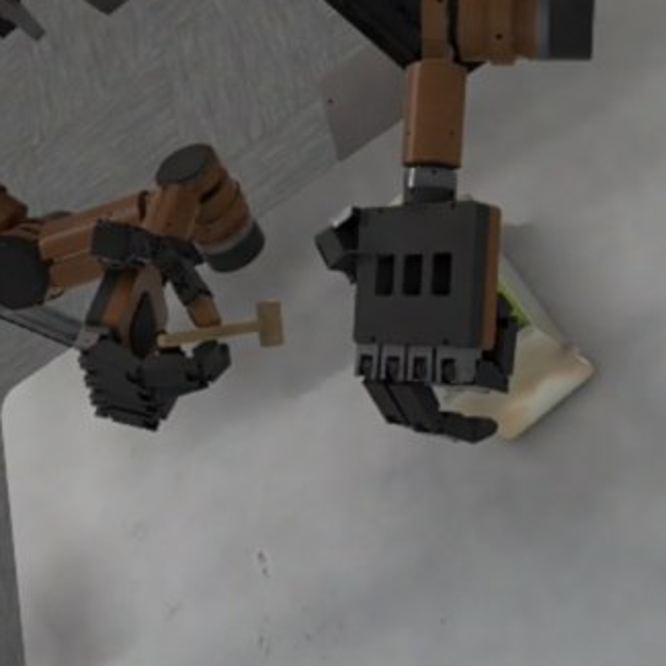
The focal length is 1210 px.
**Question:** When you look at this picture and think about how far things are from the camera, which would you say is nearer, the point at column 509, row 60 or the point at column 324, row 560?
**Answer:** the point at column 509, row 60

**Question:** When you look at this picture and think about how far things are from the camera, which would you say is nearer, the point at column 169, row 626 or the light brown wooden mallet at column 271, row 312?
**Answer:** the light brown wooden mallet at column 271, row 312

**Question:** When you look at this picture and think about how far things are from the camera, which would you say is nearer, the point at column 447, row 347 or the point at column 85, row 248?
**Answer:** the point at column 447, row 347

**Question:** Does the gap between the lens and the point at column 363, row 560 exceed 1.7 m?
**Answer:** no

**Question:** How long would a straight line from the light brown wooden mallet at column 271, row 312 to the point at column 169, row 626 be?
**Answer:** 0.51 m

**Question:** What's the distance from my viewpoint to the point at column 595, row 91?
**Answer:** 1.37 m

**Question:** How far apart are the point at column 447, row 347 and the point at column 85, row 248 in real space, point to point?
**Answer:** 0.59 m

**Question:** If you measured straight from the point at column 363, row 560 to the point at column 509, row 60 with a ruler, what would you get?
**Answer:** 0.61 m

